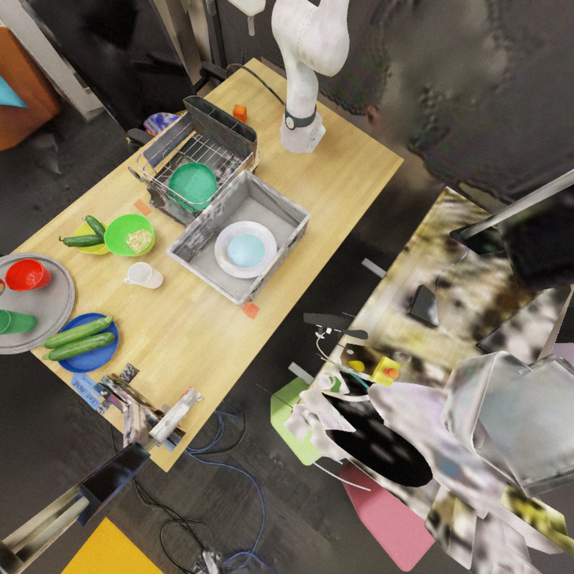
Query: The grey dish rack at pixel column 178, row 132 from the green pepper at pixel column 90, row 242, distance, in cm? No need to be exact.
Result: 52 centimeters
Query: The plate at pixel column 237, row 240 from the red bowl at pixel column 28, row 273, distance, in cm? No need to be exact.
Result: 70 centimeters
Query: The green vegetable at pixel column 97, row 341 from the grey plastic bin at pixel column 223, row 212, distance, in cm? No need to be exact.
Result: 58 centimeters
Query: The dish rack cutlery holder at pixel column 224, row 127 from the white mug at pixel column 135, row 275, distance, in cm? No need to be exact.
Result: 60 centimeters
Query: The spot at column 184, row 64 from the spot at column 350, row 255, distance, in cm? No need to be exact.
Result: 179 centimeters
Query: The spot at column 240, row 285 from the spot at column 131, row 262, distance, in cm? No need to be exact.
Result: 40 centimeters
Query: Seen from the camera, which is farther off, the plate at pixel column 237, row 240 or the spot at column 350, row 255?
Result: The spot at column 350, row 255
